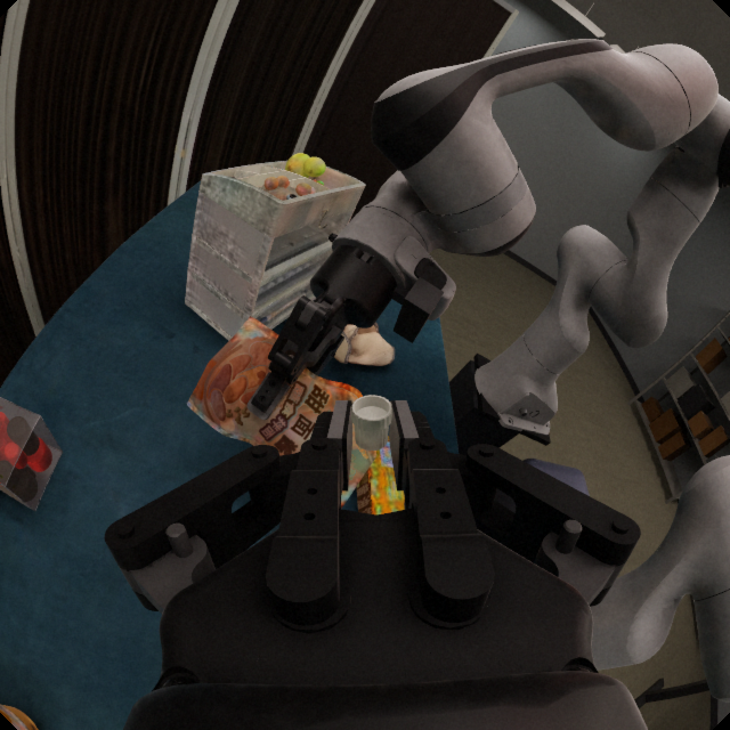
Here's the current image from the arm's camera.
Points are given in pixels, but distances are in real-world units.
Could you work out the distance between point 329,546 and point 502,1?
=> 172.8 cm
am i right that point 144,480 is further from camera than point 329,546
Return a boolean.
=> true
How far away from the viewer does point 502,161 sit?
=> 22.8 cm
